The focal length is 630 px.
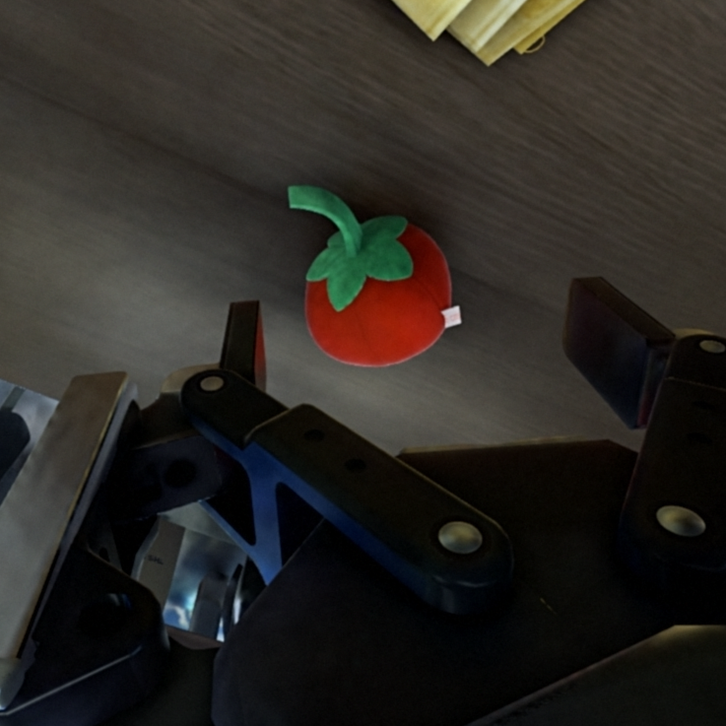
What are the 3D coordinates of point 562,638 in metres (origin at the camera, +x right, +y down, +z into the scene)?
(0.021, 0.029, 0.072)

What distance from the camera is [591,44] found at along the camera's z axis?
199 millimetres

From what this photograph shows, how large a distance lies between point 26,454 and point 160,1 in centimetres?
143.4

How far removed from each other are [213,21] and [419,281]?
0.349ft

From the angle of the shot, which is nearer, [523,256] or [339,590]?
[339,590]

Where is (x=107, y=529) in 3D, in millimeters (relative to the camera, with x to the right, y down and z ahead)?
(-38, 25, 93)

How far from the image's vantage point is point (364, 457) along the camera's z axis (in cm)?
8.8

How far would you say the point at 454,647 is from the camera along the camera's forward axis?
71 mm

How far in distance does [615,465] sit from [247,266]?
18.3 cm

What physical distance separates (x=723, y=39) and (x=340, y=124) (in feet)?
0.40

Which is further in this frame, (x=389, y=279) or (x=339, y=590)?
(x=389, y=279)

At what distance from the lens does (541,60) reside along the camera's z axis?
202 mm

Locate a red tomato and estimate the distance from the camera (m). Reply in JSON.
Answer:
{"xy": [400, 286], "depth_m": 0.206}

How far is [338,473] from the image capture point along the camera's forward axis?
8.6 centimetres

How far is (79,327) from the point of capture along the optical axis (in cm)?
27.1

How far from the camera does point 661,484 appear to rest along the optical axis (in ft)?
0.27

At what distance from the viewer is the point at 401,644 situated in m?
0.07

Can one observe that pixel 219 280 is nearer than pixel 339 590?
No
